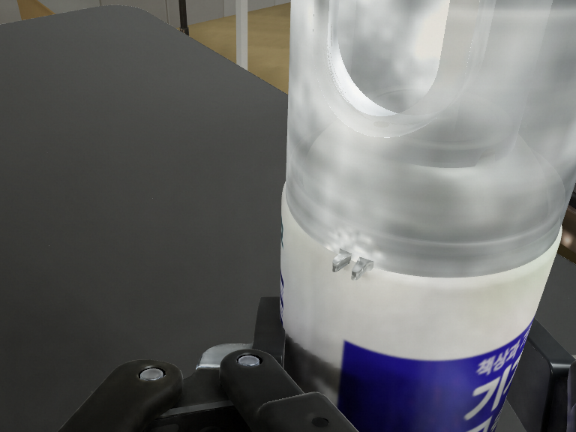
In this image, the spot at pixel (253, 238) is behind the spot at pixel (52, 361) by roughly 89 millimetres.
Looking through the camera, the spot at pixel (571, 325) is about 351 millimetres away.
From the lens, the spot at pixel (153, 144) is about 495 millimetres away.
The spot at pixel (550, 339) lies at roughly 138 millimetres from the camera.
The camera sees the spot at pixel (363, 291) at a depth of 108 millimetres.
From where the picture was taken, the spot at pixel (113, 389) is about 106 millimetres away.
